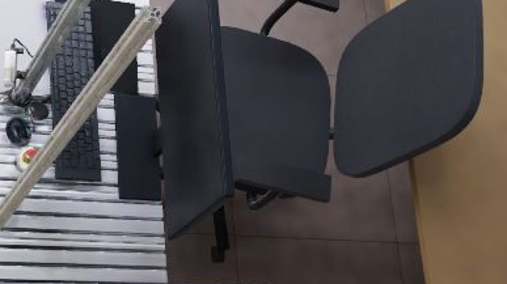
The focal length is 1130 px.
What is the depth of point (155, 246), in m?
2.657
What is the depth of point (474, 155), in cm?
312.2
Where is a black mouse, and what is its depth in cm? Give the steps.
Position in the image: (18, 130)
Edge pixels: (18, 116), (18, 146)
Size in the image = 146 - 116 = 30 px
Real size: about 6.9 cm
Distance from the camera = focal length * real size / size in the image = 1130 * 6.9 / 30 = 259.9 cm
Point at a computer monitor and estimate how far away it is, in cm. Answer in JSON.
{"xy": [182, 98], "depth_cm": 251.9}
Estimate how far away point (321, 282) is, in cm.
365.1
